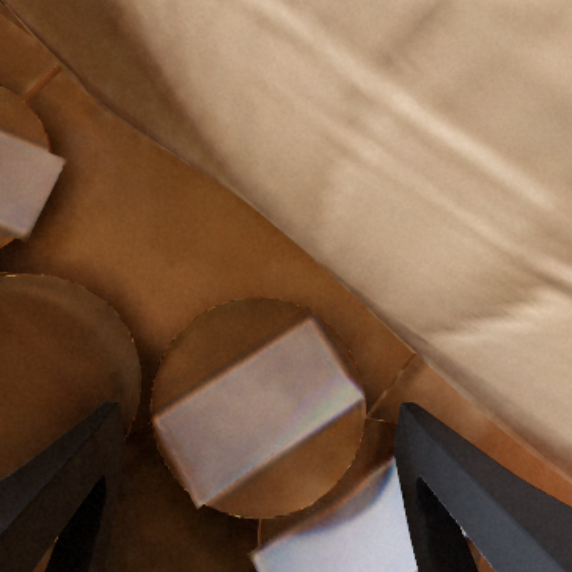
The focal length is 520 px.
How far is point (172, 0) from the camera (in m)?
0.061
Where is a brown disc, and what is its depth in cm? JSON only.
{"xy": [267, 388], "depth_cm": 12.3}
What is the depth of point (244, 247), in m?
0.139
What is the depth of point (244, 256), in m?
0.138
